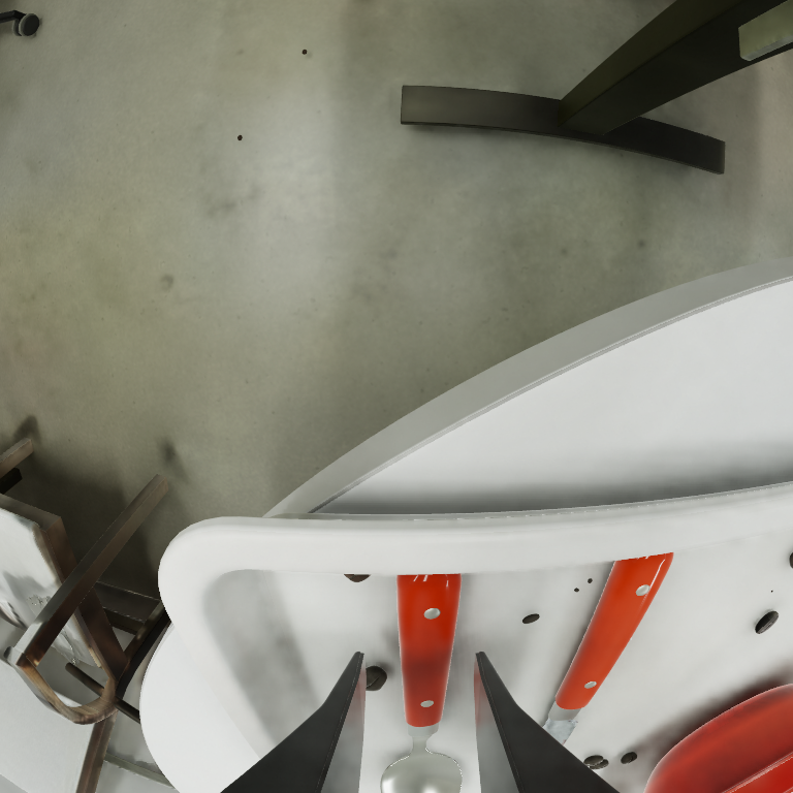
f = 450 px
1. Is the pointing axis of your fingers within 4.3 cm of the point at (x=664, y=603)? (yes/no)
No
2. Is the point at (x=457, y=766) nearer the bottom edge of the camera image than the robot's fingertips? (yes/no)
Yes
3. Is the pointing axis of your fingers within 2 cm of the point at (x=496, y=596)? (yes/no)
No
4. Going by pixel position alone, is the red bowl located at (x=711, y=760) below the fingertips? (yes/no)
Yes
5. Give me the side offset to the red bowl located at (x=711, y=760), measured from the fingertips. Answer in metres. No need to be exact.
0.14 to the right
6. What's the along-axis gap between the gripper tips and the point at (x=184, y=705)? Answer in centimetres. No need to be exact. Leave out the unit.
5
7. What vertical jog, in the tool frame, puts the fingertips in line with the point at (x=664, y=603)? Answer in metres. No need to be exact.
0.01 up
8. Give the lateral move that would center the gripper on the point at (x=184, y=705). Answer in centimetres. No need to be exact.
12 to the left
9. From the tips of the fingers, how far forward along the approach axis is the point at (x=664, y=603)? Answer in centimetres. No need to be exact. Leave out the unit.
1
